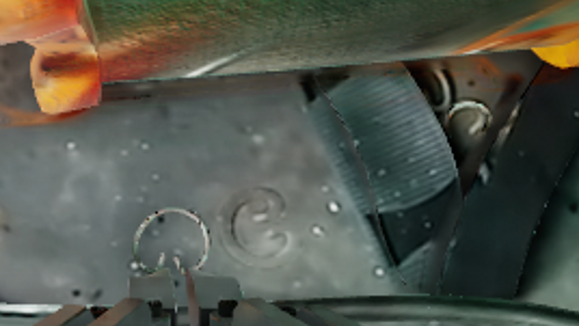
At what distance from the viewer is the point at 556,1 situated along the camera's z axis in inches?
9.42

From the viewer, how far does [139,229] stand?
0.950 ft

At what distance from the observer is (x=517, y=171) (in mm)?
314

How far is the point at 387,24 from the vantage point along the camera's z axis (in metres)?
0.237

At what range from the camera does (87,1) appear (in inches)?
6.99

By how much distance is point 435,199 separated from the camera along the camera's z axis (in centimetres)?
31.6

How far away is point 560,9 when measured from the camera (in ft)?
0.820

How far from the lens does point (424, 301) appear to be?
0.880 ft
